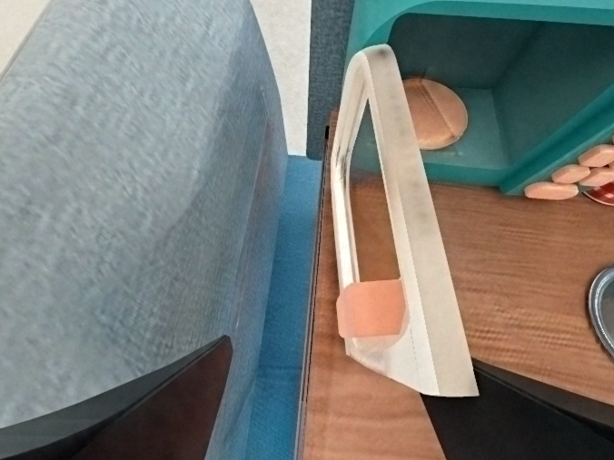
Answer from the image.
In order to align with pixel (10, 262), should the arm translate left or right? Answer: left
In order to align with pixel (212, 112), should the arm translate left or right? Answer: left
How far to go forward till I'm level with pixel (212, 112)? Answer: 16.8 centimetres
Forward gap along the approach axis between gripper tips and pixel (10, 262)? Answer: 3.4 centimetres
